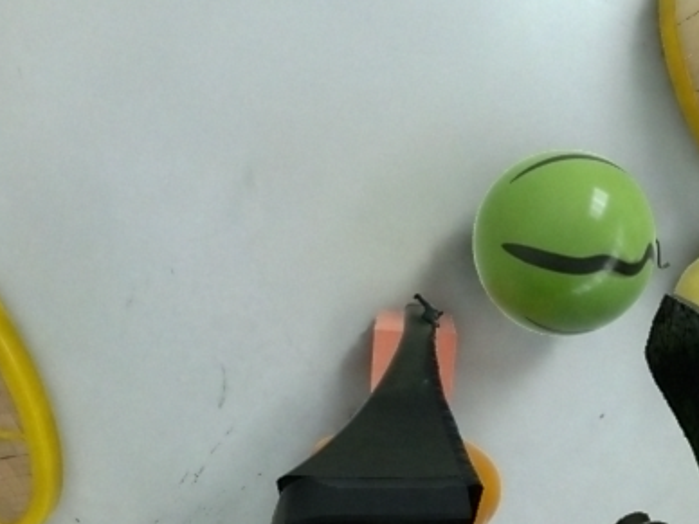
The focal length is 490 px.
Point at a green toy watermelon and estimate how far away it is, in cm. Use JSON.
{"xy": [575, 233], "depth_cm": 15.3}
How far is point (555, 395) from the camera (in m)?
0.233
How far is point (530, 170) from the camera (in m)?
0.170
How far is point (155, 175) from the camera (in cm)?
23.0
